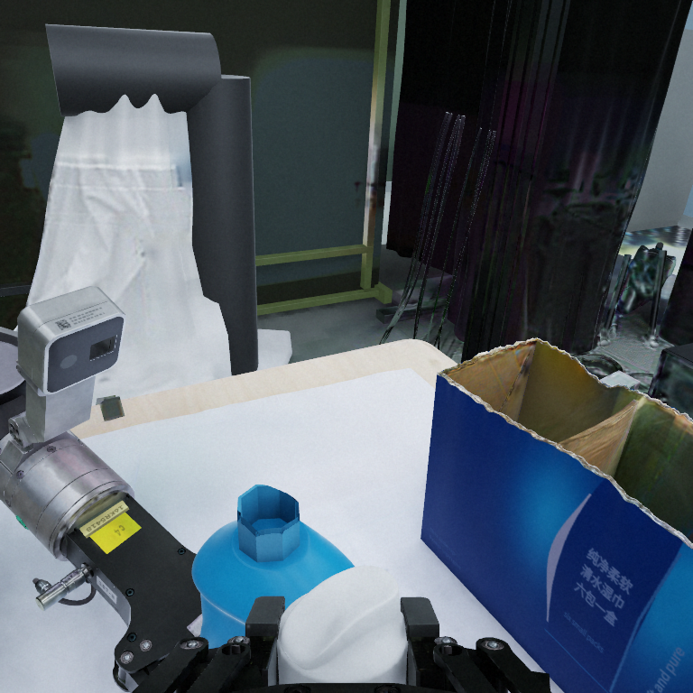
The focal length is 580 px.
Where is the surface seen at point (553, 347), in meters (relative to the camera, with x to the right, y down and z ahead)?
(0.158, 0.001, 0.440)

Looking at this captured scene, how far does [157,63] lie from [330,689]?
1539mm

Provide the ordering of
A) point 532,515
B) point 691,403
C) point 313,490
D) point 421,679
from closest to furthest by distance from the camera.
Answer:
point 421,679 → point 532,515 → point 313,490 → point 691,403

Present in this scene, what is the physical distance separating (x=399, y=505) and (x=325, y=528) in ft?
0.24

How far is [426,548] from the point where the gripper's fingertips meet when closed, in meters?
0.34

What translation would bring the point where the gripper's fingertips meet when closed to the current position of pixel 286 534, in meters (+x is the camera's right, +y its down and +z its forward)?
(-0.023, 0.000, 0.081)

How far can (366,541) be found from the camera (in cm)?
47.8

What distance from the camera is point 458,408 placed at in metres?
0.40

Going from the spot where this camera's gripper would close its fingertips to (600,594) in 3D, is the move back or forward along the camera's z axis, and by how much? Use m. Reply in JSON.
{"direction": "forward", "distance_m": 0.173}

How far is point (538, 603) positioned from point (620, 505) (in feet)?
0.37

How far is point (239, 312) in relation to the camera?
1757 mm

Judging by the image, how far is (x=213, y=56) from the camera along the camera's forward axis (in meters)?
1.43

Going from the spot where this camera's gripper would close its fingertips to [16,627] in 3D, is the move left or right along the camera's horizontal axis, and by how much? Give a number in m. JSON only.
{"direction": "left", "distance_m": 0.226}

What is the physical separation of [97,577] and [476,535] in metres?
0.25

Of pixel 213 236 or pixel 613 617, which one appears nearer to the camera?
pixel 613 617

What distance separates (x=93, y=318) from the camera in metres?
0.27

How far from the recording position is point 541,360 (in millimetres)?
449

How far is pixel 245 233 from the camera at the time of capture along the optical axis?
1668mm

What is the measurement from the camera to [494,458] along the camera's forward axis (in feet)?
1.24

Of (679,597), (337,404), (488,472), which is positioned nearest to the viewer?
(679,597)

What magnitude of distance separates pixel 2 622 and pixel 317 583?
0.29 m

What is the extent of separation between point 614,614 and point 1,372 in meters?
0.40

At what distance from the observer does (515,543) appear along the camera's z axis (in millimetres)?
380

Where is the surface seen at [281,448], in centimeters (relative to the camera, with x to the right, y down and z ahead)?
(-6.6, 10.4, 58.2)

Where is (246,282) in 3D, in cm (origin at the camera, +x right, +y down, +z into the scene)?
(-30.1, -19.2, 173.6)

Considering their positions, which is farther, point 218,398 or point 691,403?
point 691,403

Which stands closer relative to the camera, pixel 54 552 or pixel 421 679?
pixel 421 679
